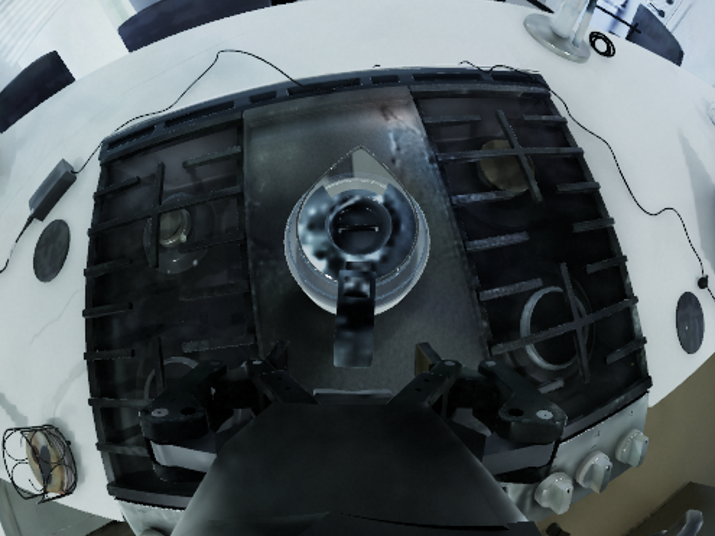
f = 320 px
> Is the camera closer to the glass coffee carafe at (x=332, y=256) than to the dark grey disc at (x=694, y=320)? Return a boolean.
true
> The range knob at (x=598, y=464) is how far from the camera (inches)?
approximately 10.4 inches
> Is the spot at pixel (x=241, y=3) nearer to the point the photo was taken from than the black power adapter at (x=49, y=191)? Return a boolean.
false
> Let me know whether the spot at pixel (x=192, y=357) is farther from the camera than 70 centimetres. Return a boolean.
false
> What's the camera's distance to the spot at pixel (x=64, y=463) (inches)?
approximately 9.8 inches
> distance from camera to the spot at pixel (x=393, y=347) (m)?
approximately 0.309 metres
